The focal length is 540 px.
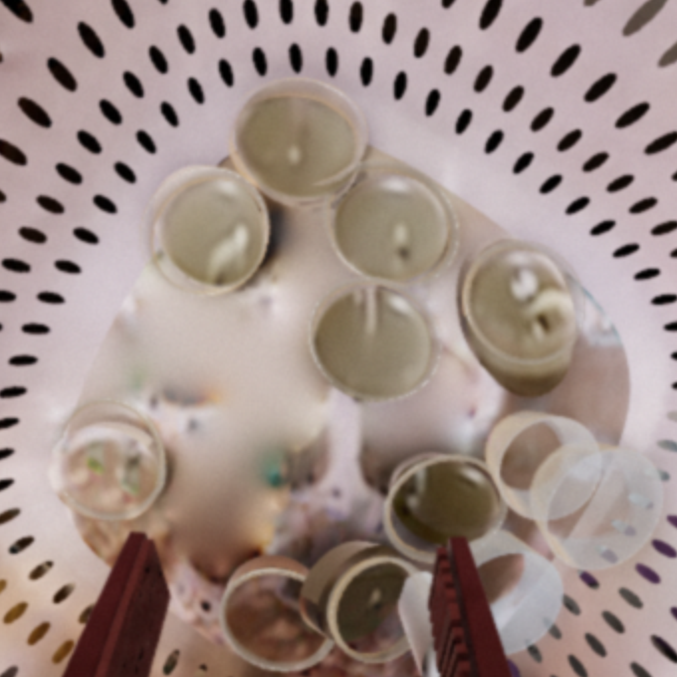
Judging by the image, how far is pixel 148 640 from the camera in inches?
3.86

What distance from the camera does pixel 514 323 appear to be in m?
0.18

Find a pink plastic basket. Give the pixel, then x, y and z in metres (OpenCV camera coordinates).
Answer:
(220, 393), at (-0.043, 0.019, 0.192)

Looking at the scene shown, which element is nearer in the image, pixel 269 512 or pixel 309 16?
pixel 309 16

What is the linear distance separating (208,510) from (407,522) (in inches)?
2.94

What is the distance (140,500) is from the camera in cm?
17.9

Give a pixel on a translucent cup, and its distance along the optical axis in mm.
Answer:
(536,584), 185 mm

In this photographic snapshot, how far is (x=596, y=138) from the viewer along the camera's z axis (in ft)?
0.51

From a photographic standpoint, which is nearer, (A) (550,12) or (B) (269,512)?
(A) (550,12)

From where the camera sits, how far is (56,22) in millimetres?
116

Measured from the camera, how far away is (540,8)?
4.99 inches

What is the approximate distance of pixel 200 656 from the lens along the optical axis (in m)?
0.19

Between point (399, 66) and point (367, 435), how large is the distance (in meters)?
0.13

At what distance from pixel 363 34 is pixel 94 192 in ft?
0.34

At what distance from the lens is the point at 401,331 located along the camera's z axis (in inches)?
7.10

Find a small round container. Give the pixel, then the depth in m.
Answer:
[367, 363], 0.180 m

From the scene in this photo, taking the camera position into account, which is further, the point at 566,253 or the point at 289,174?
the point at 566,253

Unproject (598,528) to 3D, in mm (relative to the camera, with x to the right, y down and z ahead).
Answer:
(109, 76, 197)

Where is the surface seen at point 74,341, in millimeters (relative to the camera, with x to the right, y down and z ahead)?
(-98, -1, 185)

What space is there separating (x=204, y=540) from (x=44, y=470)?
2.75 inches
